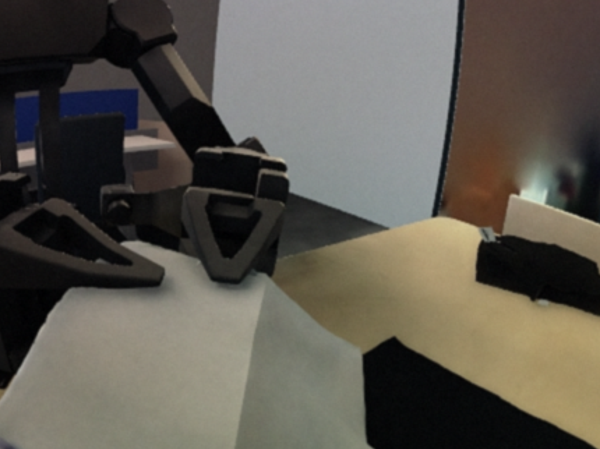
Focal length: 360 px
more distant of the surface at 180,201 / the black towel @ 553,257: the black towel @ 553,257
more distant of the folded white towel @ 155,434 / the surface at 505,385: the surface at 505,385
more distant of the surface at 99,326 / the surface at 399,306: the surface at 399,306
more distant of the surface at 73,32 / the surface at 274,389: the surface at 73,32
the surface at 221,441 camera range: 9.1cm
